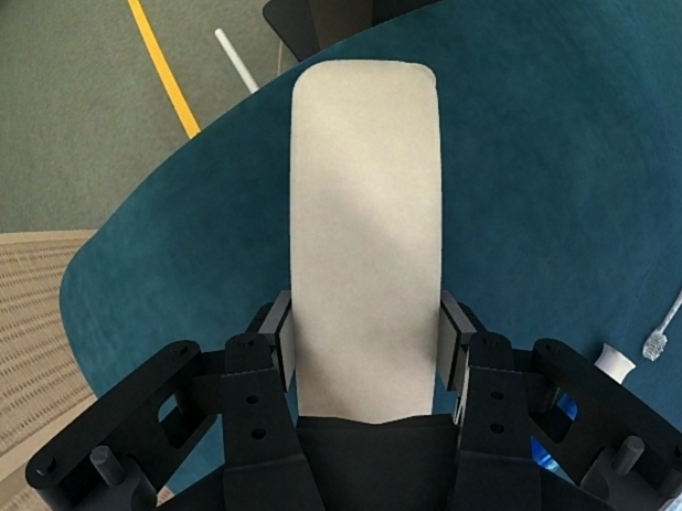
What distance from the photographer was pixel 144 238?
7.79 inches

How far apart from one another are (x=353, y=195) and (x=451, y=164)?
10.7cm

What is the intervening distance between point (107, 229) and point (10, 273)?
2.159 feet

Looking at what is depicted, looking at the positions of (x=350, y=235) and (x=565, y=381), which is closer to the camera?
(x=565, y=381)

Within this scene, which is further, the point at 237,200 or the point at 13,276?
the point at 13,276

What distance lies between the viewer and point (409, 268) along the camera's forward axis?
0.10 m

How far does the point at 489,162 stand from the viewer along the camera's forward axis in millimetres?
180

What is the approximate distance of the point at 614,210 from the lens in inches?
6.89

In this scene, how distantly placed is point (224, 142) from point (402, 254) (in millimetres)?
148

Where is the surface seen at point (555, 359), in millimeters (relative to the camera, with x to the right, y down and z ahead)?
(56, 26, 67)

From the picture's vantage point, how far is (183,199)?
0.637 ft

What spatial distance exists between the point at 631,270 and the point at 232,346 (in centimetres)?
27.3

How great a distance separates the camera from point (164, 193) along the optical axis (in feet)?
0.64

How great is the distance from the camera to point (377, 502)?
0.122 feet

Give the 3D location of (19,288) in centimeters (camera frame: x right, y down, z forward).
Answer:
(-75.1, 5.7, 47.6)

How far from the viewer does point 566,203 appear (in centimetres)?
17.8

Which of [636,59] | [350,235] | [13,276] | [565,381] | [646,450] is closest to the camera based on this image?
[646,450]

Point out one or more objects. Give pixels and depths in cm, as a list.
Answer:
- white toothbrush (650, 346): 17.1 cm
